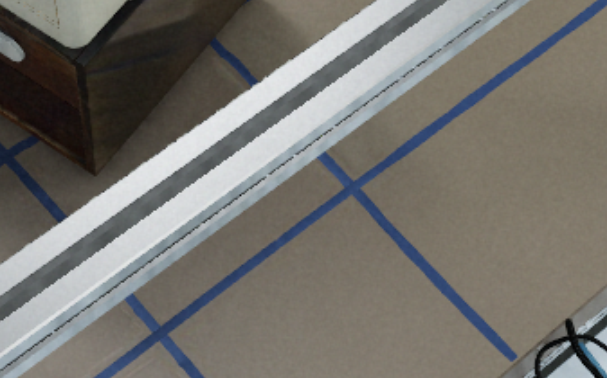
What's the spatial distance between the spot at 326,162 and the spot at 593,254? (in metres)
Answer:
0.28 m.
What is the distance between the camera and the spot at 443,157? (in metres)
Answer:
1.61 m.
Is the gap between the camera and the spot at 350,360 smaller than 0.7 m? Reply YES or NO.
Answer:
NO.
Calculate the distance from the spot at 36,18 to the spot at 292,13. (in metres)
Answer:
0.36 m.
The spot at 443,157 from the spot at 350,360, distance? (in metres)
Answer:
0.24 m.
